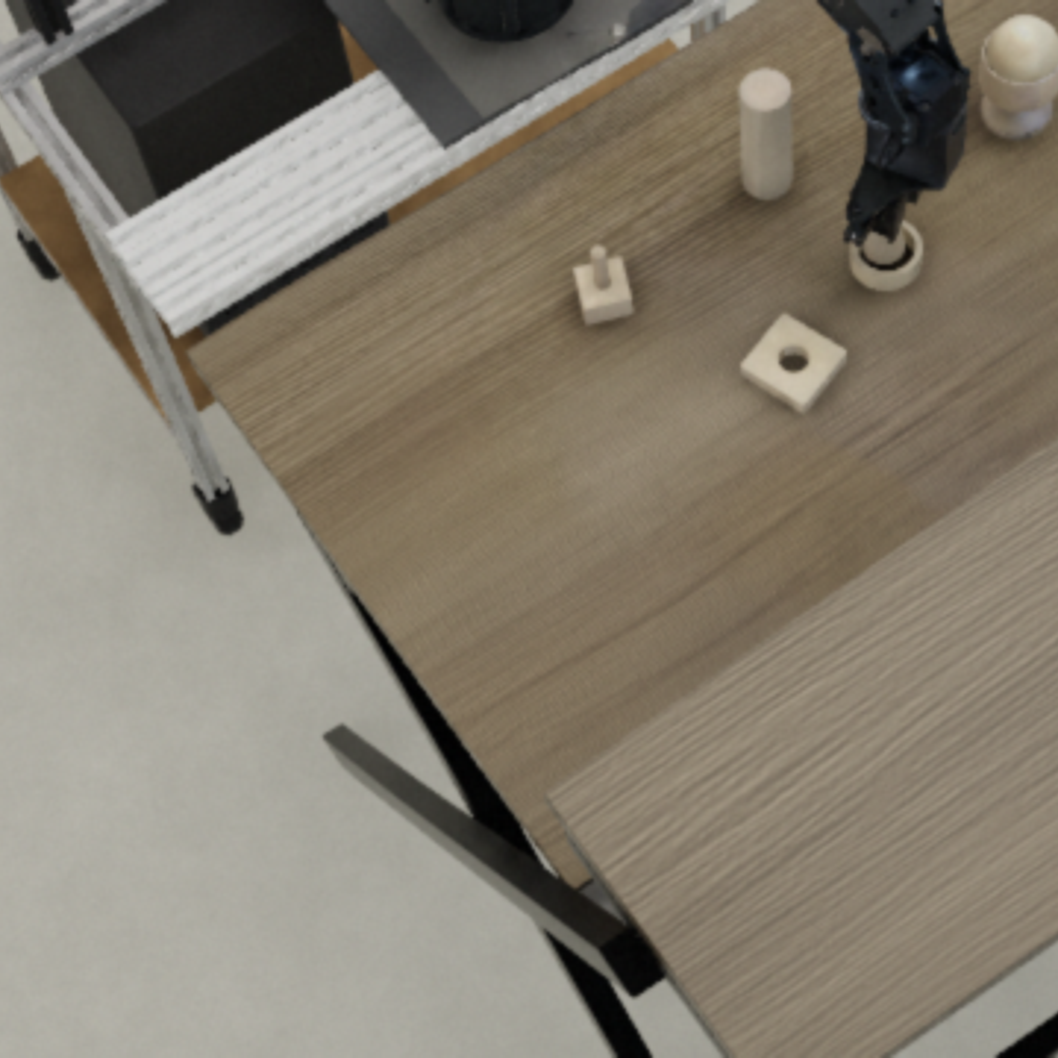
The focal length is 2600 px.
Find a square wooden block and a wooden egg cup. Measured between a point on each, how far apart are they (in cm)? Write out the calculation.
Square wooden block: at (827, 362), depth ≈ 147.5 cm
Wooden egg cup: at (1030, 113), depth ≈ 153.5 cm
Offset in the image plane ≈ 19.8 cm
Depth offset = 153.5 − 147.5 = 6.0 cm
Distance = √(offset in the image plane² + depth offset²) = √(19.8² + 6.0²) = 20.7 cm
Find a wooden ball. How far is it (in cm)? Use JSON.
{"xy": [1030, 39], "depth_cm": 147.8}
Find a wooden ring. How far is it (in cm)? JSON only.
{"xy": [906, 274], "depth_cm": 149.3}
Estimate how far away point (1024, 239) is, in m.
1.510
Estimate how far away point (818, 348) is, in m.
1.480
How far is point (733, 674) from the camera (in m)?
1.267
